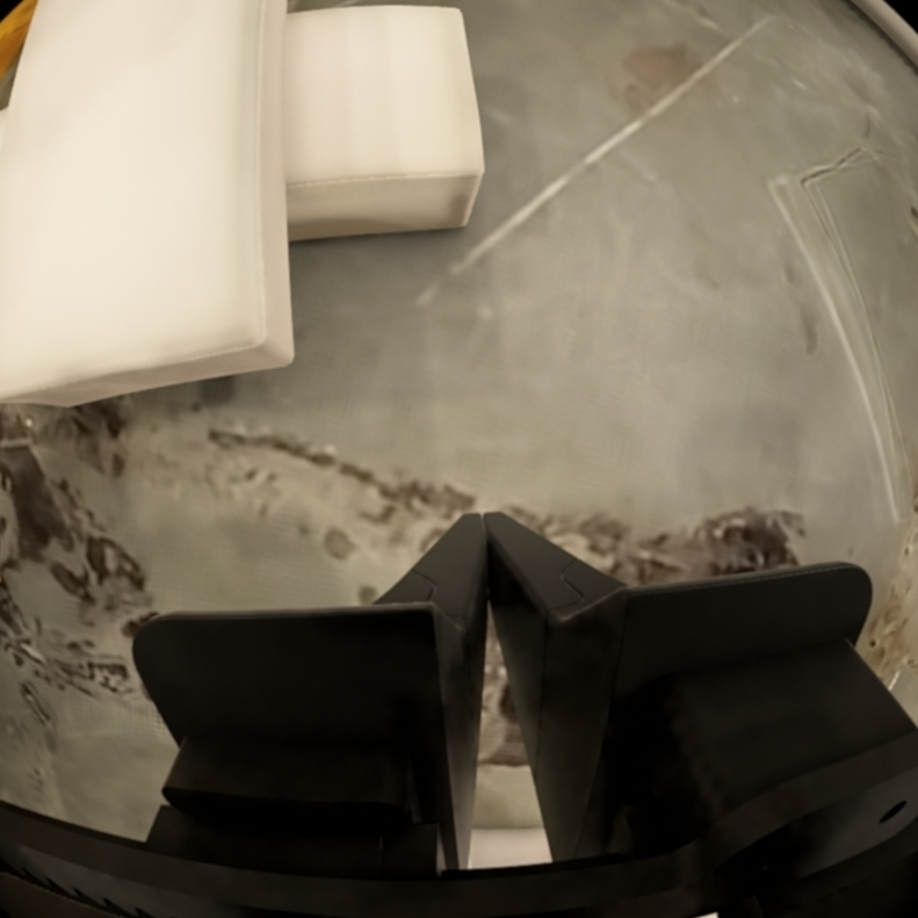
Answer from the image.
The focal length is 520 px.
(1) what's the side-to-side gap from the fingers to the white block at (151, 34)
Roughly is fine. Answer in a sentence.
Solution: The lateral shift required before the jaws line up with the white block at (151, 34) is 9 cm to the left.
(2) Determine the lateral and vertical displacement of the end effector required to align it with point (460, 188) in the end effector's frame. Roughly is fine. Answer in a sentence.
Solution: The gripper is lined up with point (460, 188) once it moves 0 cm to the left and 9 cm up.
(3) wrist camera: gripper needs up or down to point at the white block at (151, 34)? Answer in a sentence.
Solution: In the wrist camera image, pointing straight at the white block at (151, 34) requires the gripper to move up.
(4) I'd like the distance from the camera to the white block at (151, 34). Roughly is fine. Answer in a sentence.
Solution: The white block at (151, 34) is at a depth of 9 cm.
